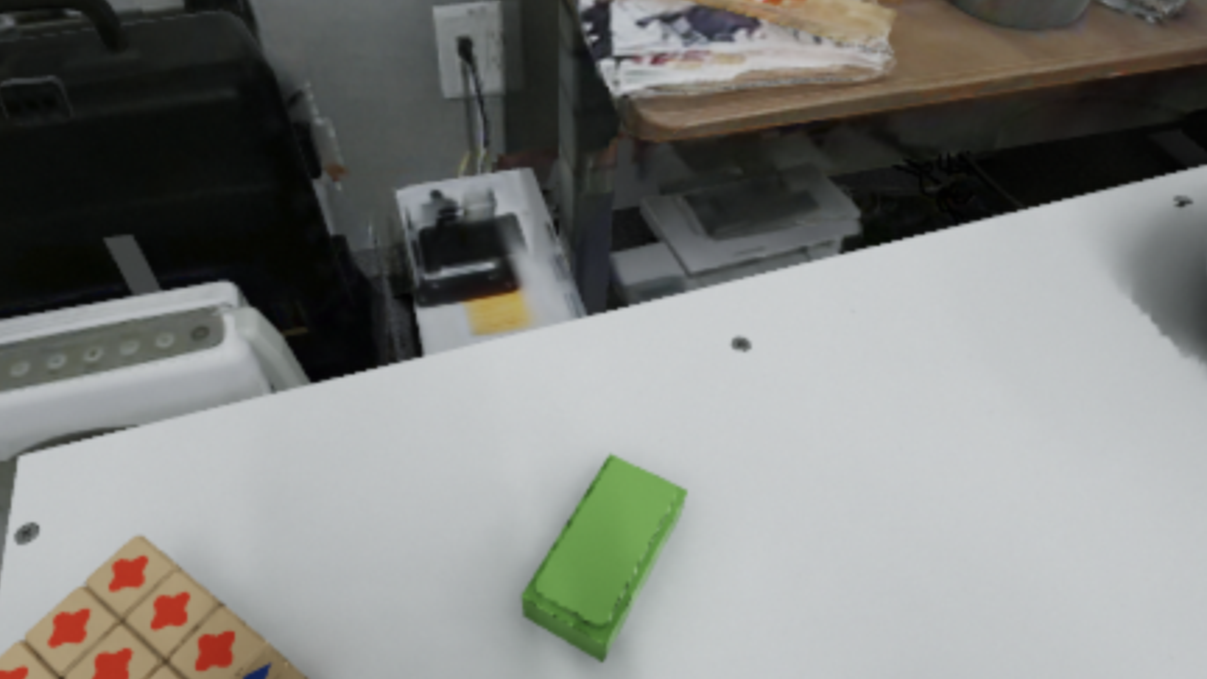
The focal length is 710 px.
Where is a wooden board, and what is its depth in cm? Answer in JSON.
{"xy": [794, 4], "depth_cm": 58.1}
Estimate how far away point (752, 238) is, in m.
1.21
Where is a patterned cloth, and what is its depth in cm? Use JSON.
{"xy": [736, 51], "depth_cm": 56.4}
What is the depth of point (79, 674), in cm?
18.5
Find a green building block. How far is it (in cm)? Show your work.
Position in the image: (602, 568)
Opposite edges: (558, 637), (647, 469)
Apparent size = sqrt((647 - 558)^2 + (637 - 469)^2) = 190 px
True size: about 6.5 cm
Distance from the camera = focal length * true size / apparent size = 710 * 6.5 / 190 = 24.3 cm
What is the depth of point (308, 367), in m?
1.10
